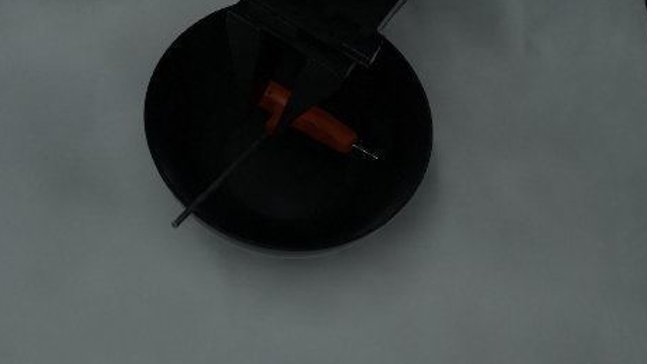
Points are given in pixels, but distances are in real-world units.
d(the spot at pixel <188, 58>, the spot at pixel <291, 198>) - 11.1 cm
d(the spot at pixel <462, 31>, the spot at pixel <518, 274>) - 17.0 cm
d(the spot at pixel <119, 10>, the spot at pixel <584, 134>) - 33.1 cm
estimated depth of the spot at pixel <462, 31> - 48.6 cm
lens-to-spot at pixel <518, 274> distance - 45.7 cm
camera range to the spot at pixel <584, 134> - 48.0 cm
